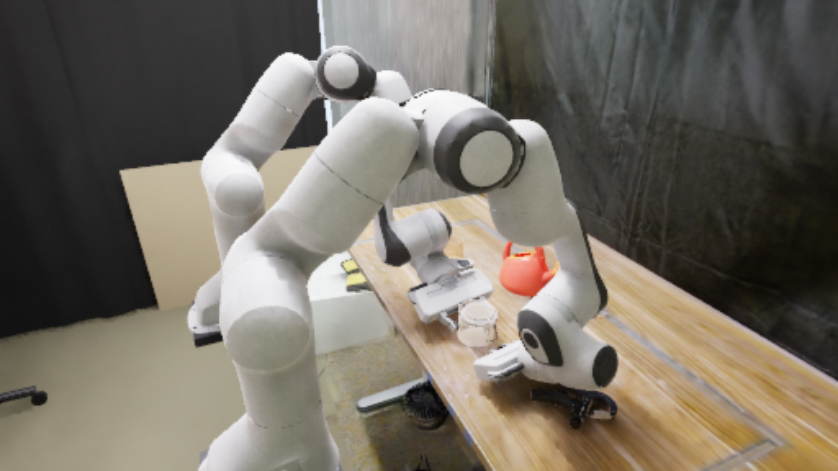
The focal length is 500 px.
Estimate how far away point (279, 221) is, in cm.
61.9
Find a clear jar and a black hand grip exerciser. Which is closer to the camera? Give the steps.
Clear jar: pixel (482, 314), depth ≈ 106.9 cm
Black hand grip exerciser: pixel (594, 396), depth ≈ 93.3 cm
Depths: 93.3 < 106.9
Answer: black hand grip exerciser
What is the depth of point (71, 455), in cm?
190.0
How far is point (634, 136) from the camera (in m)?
1.37
